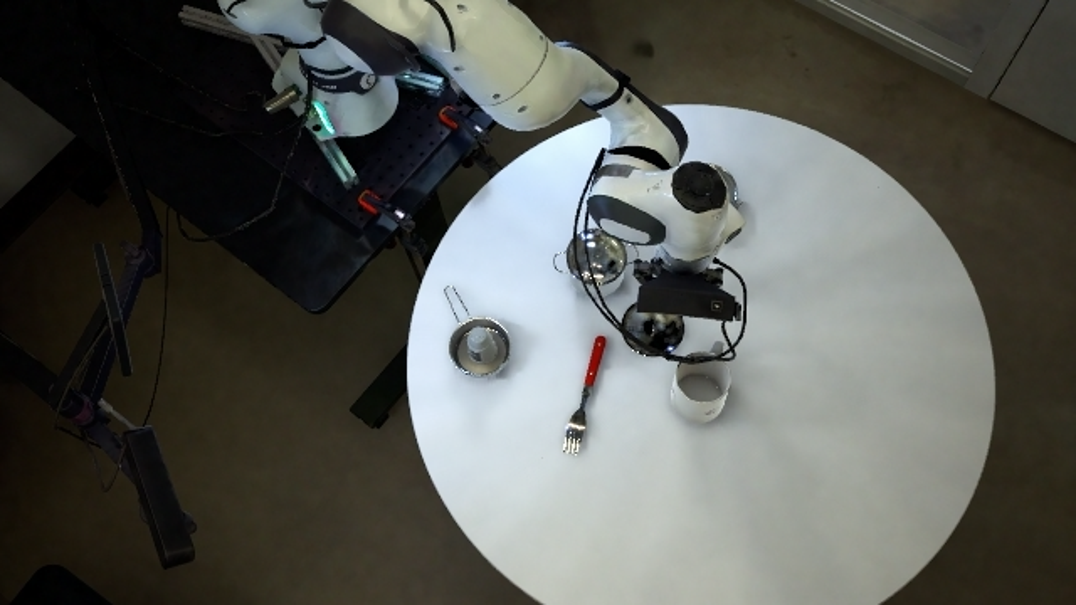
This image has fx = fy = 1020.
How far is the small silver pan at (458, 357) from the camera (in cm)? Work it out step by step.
Real size ≈ 9.1 cm
Edges: (455, 365), (488, 317)
Apparent size = sqrt((488 - 455)^2 + (365 - 317)^2) = 58 px
Depth = focal length * real size / apparent size = 1020 * 9.1 / 58 = 160.0 cm
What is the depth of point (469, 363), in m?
1.611
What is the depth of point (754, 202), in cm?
169.8
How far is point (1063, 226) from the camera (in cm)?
245.6
